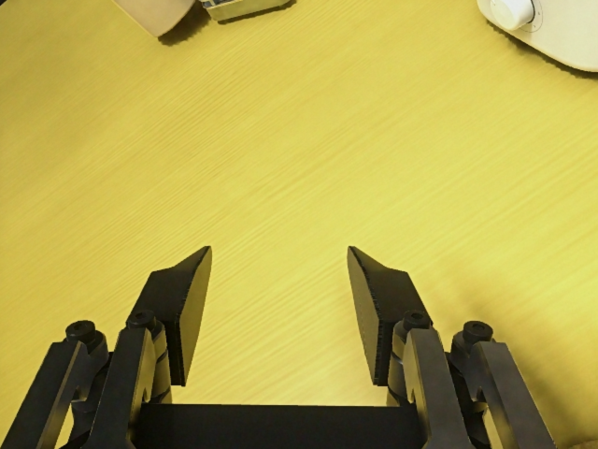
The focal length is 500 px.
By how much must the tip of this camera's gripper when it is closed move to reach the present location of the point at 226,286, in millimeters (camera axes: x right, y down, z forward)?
(-42, 32, 154)

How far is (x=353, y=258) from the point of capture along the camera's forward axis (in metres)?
0.166

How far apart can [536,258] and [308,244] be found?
132mm

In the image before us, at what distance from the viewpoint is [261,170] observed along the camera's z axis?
0.376m

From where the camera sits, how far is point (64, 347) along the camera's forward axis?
0.319 feet

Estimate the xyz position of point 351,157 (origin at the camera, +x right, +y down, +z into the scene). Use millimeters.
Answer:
(36, -46, 345)

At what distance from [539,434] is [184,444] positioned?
0.057 metres

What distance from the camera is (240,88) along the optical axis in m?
0.437

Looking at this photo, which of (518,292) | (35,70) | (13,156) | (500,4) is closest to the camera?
(518,292)

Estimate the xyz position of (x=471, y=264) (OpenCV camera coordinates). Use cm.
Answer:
(9.3, 2.2, 27.4)

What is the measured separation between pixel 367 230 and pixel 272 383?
108 mm

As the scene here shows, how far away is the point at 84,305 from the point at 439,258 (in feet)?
0.891

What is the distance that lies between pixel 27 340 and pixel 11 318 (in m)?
0.036

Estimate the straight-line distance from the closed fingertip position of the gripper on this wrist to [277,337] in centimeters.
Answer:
13.2

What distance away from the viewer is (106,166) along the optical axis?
0.467 meters

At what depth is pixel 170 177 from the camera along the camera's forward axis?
418mm

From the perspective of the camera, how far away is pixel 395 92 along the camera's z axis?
1.175 ft

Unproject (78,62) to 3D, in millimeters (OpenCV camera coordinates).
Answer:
(-271, -199, 602)

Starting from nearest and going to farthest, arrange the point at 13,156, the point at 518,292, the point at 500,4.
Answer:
1. the point at 518,292
2. the point at 500,4
3. the point at 13,156

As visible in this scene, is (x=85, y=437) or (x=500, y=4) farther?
(x=500, y=4)

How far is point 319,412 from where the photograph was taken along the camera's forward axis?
9.2 cm

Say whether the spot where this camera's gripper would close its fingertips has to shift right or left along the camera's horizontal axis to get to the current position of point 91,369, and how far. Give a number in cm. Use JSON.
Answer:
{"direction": "left", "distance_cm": 3.8}

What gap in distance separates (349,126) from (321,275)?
0.381ft

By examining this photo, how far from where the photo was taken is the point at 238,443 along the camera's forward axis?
8.4 centimetres

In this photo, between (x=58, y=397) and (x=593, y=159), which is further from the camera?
(x=593, y=159)

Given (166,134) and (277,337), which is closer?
(277,337)

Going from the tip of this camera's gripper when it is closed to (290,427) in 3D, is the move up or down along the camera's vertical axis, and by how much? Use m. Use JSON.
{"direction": "down", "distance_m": 0.026}
